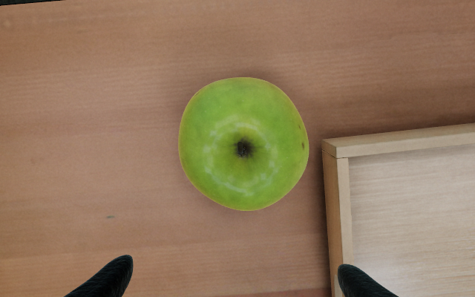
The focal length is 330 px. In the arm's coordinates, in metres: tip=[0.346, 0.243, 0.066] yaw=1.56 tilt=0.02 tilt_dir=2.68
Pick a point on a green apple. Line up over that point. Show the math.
Green apple: pixel (244, 121)
Where the gripper would land: (235, 185)
Gap right in the picture ≈ 0.004 m
Gap up in the picture ≈ 0.054 m
Picture right, in the arm's axes = (cos(yaw), sin(yaw)) = (cos(1.56), sin(1.56)) = (0.011, 1.000)
Picture up, in the arm's axes = (-sin(yaw), cos(yaw)) = (-1.000, 0.011)
Move = gap right × picture right + gap up × picture up = 0.004 × (0.011, 1.000) + 0.054 × (-1.000, 0.011) = (-0.054, 0.005) m
New position = tip + move = (0.346, 0.243) + (-0.054, 0.005) = (0.292, 0.248) m
Distance to move = √((-0.054)² + 0.005²) = 0.054 m
Already lined up (within 0.02 m)? 0.054 ≥ 0.02, so no
